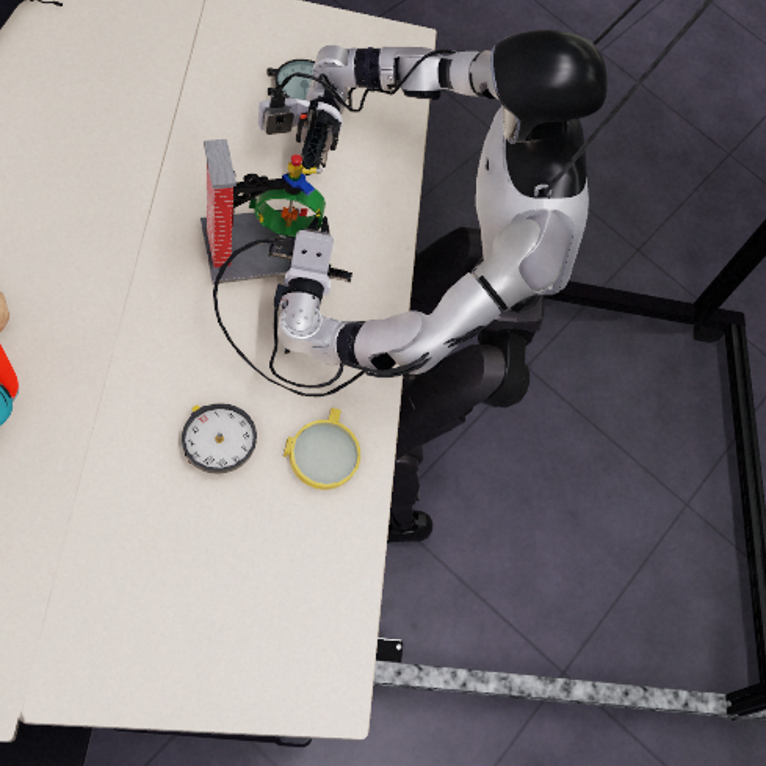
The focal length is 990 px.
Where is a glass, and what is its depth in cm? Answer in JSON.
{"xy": [332, 462], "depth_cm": 134.6}
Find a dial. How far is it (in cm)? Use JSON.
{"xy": [226, 442], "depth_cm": 132.5}
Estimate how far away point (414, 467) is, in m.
1.789
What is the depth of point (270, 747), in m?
1.866
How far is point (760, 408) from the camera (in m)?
2.532
